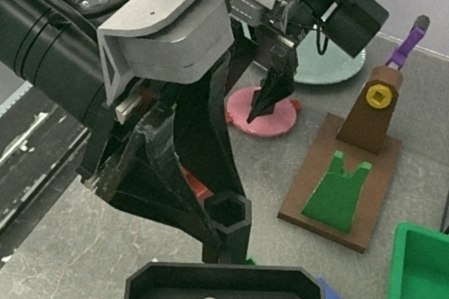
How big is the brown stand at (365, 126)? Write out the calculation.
Actual size ~ 24.6 cm
Edges: (319, 235), (391, 67)
Apparent size = sqrt((391 - 319)**2 + (235 - 67)**2) = 183 px
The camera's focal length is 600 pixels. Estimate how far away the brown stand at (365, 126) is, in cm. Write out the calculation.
Depth = focal length * actual size / apparent size = 600 * 24.6 / 183 = 80.7 cm
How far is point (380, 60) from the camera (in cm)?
104.6
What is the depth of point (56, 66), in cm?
34.0
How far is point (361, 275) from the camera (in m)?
0.748
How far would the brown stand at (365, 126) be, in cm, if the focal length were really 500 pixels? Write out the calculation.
Depth = focal length * actual size / apparent size = 500 * 24.6 / 183 = 67.2 cm
